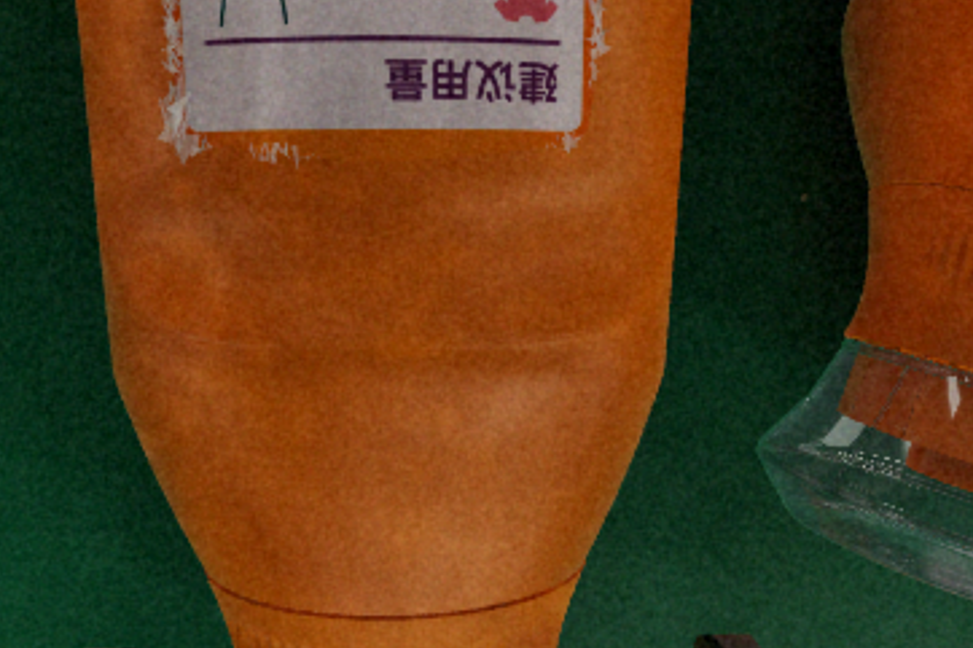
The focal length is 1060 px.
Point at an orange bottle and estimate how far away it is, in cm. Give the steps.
Pixel: (283, 47)
Edge pixels: (104, 297), (668, 297)
Size in the image = 668 - 104 = 564 px
Real size ~ 6.9 cm
Depth = focal length * real size / size in the image = 1060 * 6.9 / 564 = 13.0 cm
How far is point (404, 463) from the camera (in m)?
0.123
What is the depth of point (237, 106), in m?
0.126
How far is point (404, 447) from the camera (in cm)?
12.2
